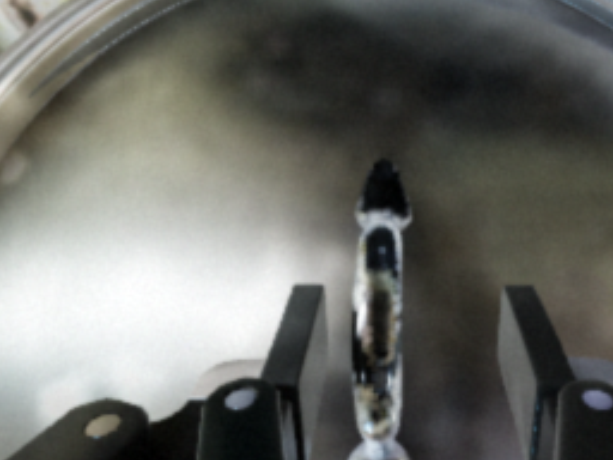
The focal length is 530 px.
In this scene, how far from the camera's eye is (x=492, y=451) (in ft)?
0.45

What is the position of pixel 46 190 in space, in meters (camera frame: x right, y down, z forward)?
(-0.083, -0.012, 0.194)

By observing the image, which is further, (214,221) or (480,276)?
(214,221)

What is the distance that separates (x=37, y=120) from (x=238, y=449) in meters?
0.17

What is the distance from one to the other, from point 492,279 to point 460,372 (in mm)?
29

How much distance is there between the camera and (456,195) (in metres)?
0.16

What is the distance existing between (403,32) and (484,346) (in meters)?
0.11

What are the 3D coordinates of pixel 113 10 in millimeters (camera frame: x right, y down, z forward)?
(-66, -78, 210)

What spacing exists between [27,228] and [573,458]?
17.9 centimetres

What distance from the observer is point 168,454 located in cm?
8.3

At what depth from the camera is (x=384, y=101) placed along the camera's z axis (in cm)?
17.6

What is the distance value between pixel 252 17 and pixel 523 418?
167 mm

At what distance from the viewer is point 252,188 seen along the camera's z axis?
17.2 cm

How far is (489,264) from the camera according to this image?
5.94 inches

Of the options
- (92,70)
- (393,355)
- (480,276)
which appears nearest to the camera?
(393,355)

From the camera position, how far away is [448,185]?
0.16 metres

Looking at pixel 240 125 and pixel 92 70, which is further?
pixel 92 70

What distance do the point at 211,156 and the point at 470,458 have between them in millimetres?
121

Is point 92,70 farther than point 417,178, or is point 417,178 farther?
point 92,70

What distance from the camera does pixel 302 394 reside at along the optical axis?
0.10m

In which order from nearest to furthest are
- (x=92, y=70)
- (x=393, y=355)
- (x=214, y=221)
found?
1. (x=393, y=355)
2. (x=214, y=221)
3. (x=92, y=70)

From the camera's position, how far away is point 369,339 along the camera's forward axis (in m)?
0.12

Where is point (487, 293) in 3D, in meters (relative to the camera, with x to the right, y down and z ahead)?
(0.053, 0.019, 0.148)
